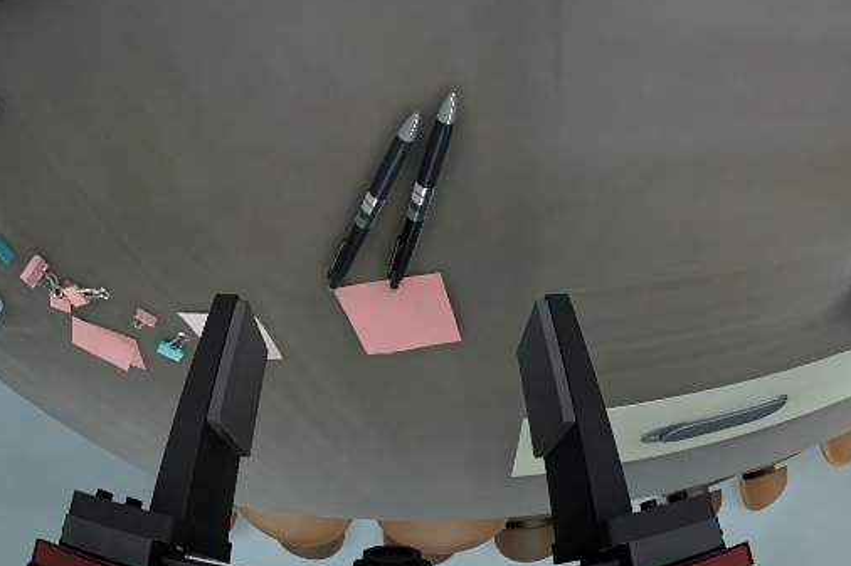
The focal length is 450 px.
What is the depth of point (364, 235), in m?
0.250
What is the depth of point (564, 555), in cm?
8.3
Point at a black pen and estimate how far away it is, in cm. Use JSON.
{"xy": [392, 162], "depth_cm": 21.1}
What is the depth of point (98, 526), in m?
0.063
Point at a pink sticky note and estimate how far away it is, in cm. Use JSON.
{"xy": [382, 311], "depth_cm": 31.1}
